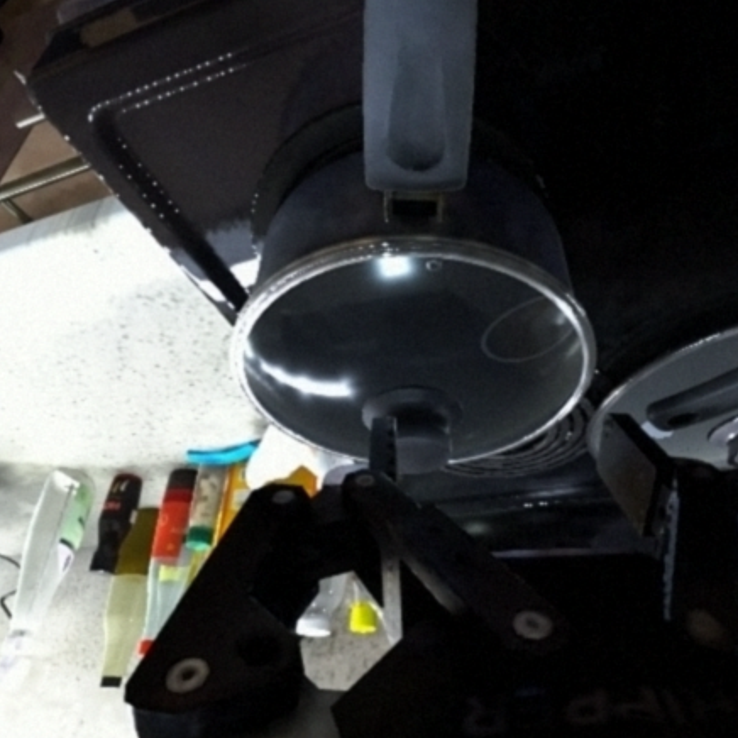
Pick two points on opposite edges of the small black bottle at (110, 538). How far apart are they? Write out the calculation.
Physical size ~ 14.2 cm
Opposite edges: (98, 575), (132, 474)
Apparent size = sqrt((132 - 98)**2 + (575 - 474)**2) = 107 px
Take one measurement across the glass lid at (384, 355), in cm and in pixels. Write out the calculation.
Physical size ~ 18.5 cm
Opposite edges: (230, 355), (595, 355)
Apparent size = 595 - 230 = 365 px
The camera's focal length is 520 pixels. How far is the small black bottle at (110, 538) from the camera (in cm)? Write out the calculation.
Distance from the camera = focal length * physical size / apparent size = 520 * 14.2 / 107 = 69.0 cm
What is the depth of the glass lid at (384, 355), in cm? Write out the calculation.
Distance from the camera = focal length * physical size / apparent size = 520 * 18.5 / 365 = 26.4 cm
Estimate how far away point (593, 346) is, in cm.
25.9
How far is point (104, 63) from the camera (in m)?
0.230
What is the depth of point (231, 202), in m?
0.302
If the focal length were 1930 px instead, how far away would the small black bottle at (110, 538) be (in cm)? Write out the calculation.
Distance from the camera = focal length * physical size / apparent size = 1930 * 14.2 / 107 = 256.1 cm
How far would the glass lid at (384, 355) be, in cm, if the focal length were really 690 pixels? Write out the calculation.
Distance from the camera = focal length * physical size / apparent size = 690 * 18.5 / 365 = 35.0 cm
